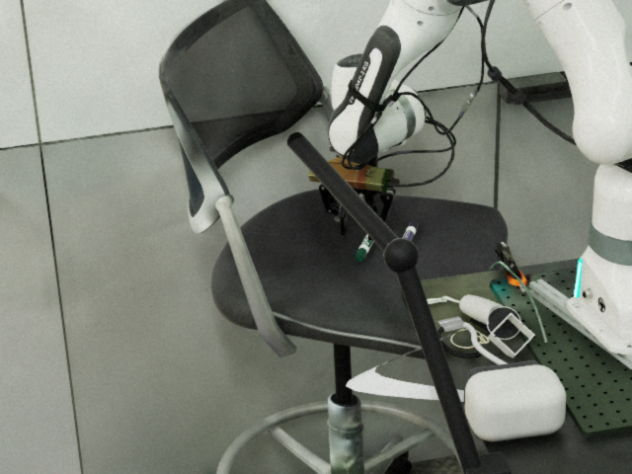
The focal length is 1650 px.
1. Please tell me whether the black office chair at pixel column 246, row 83 or the white cylinder at pixel column 489, row 313 is farther from the camera.
the black office chair
2. 0.9 m — is the white rounded box at pixel column 529, row 395 closer than that to the camera? Write 1 for yes and 0 for no.
0
3. Need the farther of point column 287, row 427 and point column 179, row 120 from the camera.
point column 287, row 427
4. point column 2, row 265 further from lens than point column 563, row 376
Write 1 for yes and 0 for no.
1
5. Tell me the distance from the viewpoint to point column 115, row 401.
about 3.43 m
6. Estimate depth: point column 216, row 286.
about 2.95 m
7. For the log: distance between the white rounded box at pixel column 529, row 395 and point column 115, row 401?
about 1.32 m
